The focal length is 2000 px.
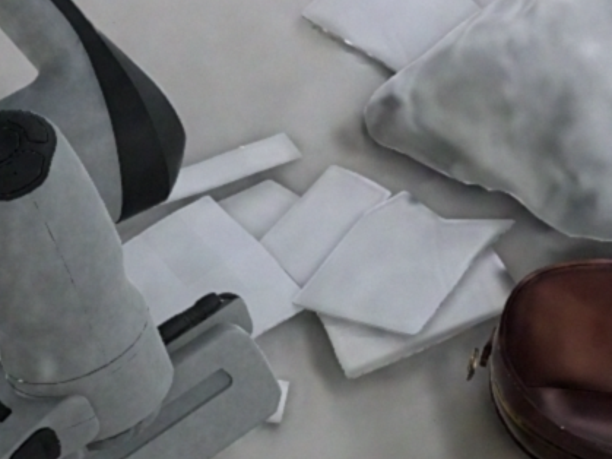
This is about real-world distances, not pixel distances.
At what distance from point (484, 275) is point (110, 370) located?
421 millimetres

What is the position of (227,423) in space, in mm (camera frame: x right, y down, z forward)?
(-47, 117, 1206)

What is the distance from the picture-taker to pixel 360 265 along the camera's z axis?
146.2 centimetres

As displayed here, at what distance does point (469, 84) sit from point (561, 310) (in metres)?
0.222

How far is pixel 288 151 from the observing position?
60.37 inches

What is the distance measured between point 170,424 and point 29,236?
7.11 inches

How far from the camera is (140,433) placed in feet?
3.852

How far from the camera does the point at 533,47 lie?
1476 mm

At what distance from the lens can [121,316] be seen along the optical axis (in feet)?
3.648

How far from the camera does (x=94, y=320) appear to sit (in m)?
1.098

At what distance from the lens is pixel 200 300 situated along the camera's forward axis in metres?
1.187

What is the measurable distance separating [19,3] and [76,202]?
169 millimetres

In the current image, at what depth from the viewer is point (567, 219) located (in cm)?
147.2

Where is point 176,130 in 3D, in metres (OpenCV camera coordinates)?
(-0.077, -0.058, 1.189)
